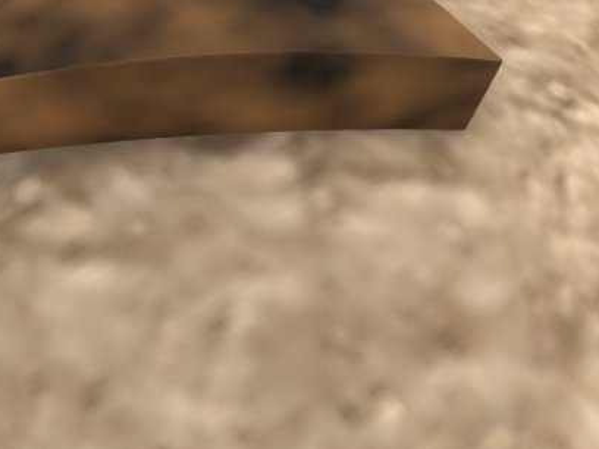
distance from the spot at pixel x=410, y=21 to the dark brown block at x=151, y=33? Somewhere around 8cm.
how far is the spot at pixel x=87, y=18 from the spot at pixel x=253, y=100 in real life 6cm or so.
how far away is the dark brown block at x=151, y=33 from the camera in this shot It's 12cm away.
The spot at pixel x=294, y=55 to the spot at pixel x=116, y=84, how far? About 5cm, straight-line.
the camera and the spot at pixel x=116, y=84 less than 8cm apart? nope
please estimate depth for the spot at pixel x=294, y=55 12cm or so.
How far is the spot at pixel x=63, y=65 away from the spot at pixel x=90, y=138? Somewhere around 3cm.
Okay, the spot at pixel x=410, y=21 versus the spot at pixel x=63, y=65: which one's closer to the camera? That would be the spot at pixel x=63, y=65.
